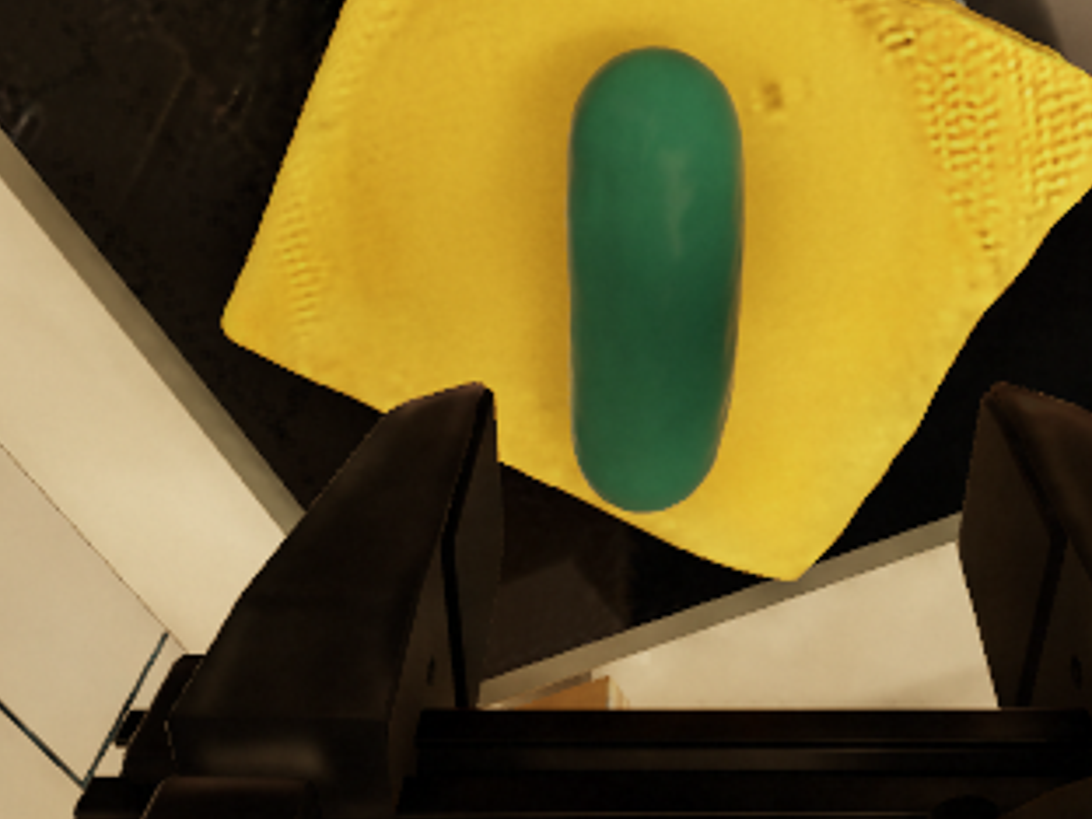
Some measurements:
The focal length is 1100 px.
Guess the length of the green rounded cylinder at pixel (659, 257). In cm, please.
Answer: It comes to about 6.8cm.
What width must the gripper clear to close on the green rounded cylinder at pixel (659, 257)? In cm, please.
Answer: Roughly 2.4cm.
What is the distance between the camera and the green rounded cylinder at pixel (659, 257)? In cm, please.
Answer: It's 14.1cm away.
